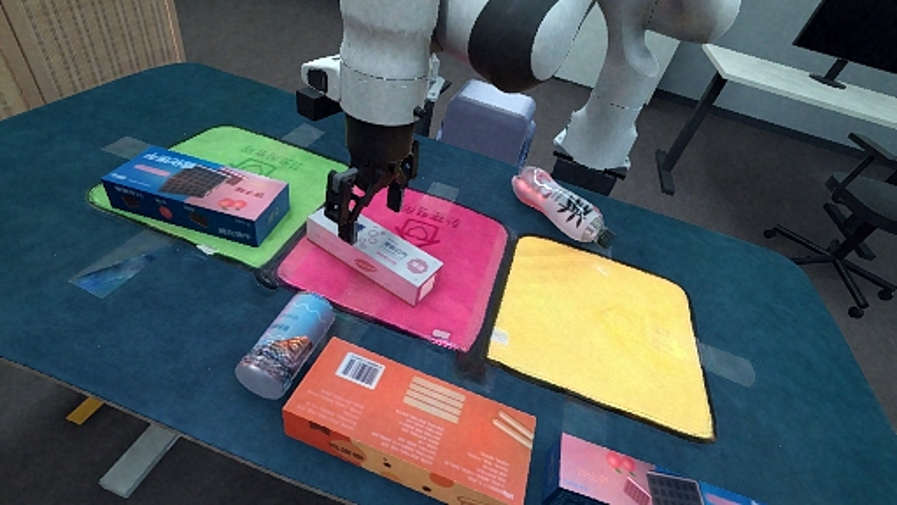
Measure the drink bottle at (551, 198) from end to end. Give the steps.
True size: about 18.3 cm
Endpoints: (518, 173), (599, 234)
Size in pixels = sqrt((599 - 518)^2 + (234 - 173)^2) = 101 px
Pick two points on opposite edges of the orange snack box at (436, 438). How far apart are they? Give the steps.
True size: about 22.3 cm
Endpoints: (299, 383), (527, 474)
Size in pixels = sqrt((527 - 299)^2 + (474 - 383)^2) = 245 px
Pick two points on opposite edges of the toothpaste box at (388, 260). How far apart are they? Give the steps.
True size: about 19.6 cm
Endpoints: (313, 213), (433, 289)
Size in pixels = sqrt((433 - 313)^2 + (289 - 213)^2) = 142 px
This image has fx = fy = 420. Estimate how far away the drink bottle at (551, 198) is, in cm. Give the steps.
Distance = focal length * true size / size in pixels = 420 * 18.3 / 101 = 76.1 cm
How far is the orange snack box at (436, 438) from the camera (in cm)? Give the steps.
Distance = focal length * true size / size in pixels = 420 * 22.3 / 245 = 38.2 cm
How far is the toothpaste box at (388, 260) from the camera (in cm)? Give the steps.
Distance = focal length * true size / size in pixels = 420 * 19.6 / 142 = 58.0 cm
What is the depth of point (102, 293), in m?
0.487
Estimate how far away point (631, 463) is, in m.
0.410
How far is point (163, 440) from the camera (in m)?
1.061
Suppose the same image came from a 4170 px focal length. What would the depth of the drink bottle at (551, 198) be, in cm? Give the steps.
Distance = focal length * true size / size in pixels = 4170 * 18.3 / 101 = 755.6 cm
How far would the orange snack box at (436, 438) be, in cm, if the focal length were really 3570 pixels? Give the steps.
Distance = focal length * true size / size in pixels = 3570 * 22.3 / 245 = 324.9 cm
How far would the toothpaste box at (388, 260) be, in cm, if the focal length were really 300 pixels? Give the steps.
Distance = focal length * true size / size in pixels = 300 * 19.6 / 142 = 41.4 cm
